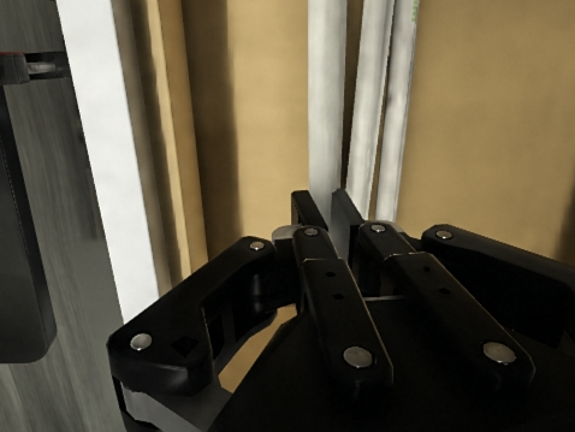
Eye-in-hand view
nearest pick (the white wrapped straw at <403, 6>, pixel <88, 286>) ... The white wrapped straw at <403, 6>.
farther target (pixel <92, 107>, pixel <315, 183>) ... Pixel <315, 183>.
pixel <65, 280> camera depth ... 41.5 in.
